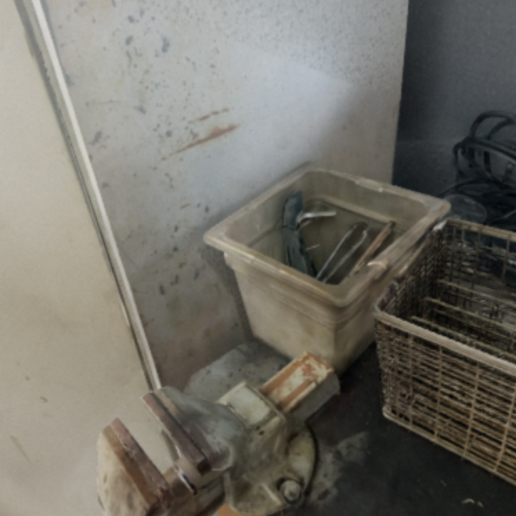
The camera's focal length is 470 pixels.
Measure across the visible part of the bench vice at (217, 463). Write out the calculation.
True size ≈ 15.3 cm
Edge pixels: (145, 394), (270, 514)
Size in the image = √((270 - 145)² + (514 - 394)²) = 173 px
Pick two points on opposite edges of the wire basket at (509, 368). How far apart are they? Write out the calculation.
True size ≈ 21.3 cm
Edge pixels: (468, 221), (468, 460)
Size in the image = 460 - 221 = 239 px
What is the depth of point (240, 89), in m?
0.472
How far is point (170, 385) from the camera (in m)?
0.625
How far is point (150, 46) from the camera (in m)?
0.406
